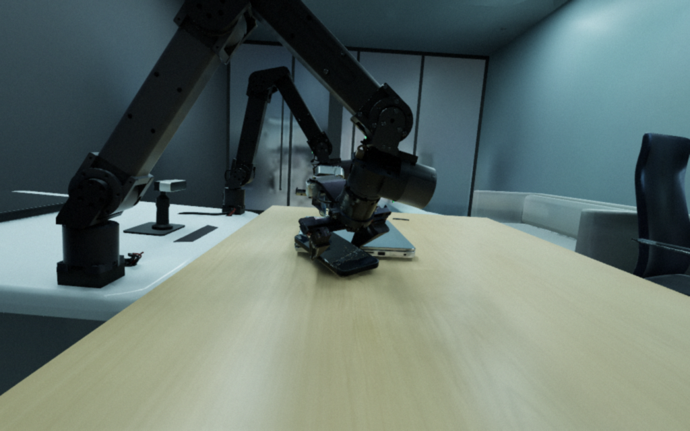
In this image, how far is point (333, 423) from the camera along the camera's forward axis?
240mm

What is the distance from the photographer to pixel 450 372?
309 millimetres

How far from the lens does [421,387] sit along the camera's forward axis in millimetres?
285

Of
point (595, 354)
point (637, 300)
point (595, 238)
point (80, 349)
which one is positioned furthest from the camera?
point (595, 238)

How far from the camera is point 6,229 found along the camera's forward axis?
0.666 metres

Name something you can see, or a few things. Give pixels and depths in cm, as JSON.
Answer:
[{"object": "black phone", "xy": [345, 252], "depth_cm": 59.8}]

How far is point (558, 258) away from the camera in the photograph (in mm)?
742

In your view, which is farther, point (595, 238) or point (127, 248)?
point (595, 238)

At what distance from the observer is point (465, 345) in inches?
14.06

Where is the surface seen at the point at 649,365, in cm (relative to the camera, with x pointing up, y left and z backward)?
(-14.5, -29.5, -34.0)

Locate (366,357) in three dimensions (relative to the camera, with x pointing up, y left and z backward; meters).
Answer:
(-0.131, -0.020, -0.323)

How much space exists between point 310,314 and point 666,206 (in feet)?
6.993

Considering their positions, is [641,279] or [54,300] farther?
[641,279]

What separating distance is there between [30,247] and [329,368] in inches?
22.93

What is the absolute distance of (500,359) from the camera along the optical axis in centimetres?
33.5

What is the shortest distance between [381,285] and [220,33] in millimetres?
390

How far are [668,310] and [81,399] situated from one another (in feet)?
2.219

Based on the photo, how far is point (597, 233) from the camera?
6.366 ft
